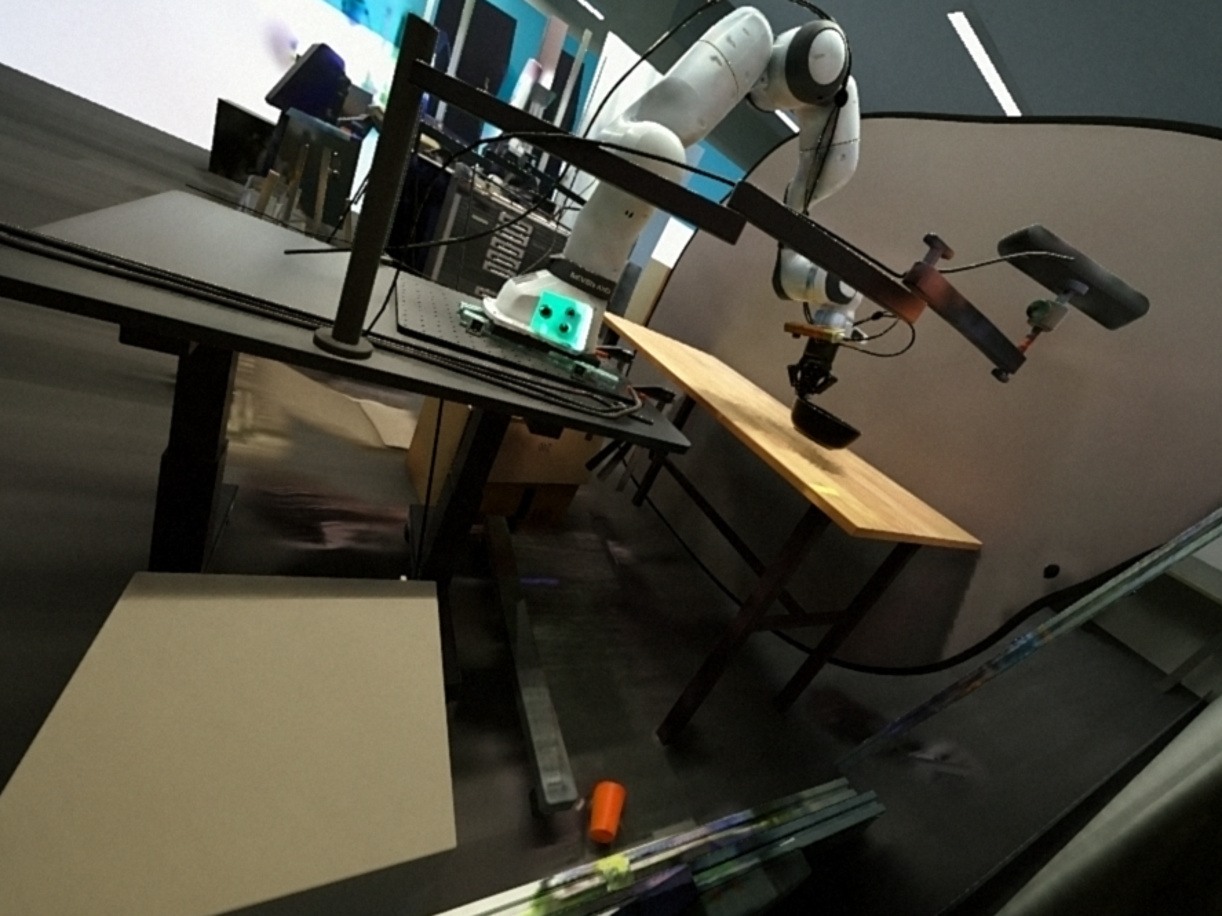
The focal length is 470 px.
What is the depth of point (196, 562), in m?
0.816
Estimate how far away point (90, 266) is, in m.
0.455
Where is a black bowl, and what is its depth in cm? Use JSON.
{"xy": [805, 415], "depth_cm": 105.2}
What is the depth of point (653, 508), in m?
2.181
